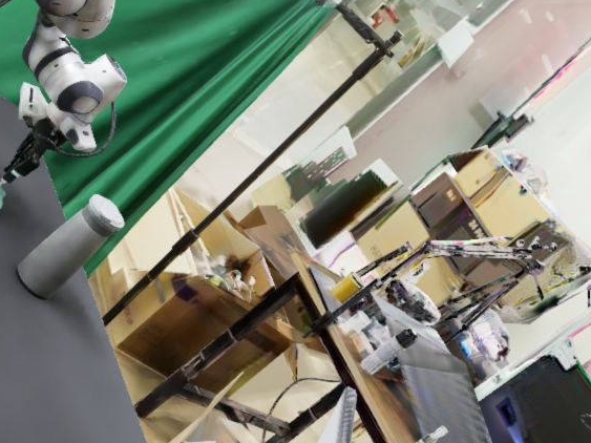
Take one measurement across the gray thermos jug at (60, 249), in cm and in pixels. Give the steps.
Actual span ≈ 9.1 cm
Endpoints: (48, 236), (79, 269)
Apparent span = √((79 − 48)² + (269 − 236)²) = 45 px
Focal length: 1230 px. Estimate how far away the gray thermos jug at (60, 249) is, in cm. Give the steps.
Depth = focal length × actual span / apparent span = 1230 × 9.1 / 45 = 248.7 cm
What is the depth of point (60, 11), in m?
2.109
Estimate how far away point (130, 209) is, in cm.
314.8
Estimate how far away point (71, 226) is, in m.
2.484
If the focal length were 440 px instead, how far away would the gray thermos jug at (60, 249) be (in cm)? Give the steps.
Depth = focal length × actual span / apparent span = 440 × 9.1 / 45 = 89.0 cm
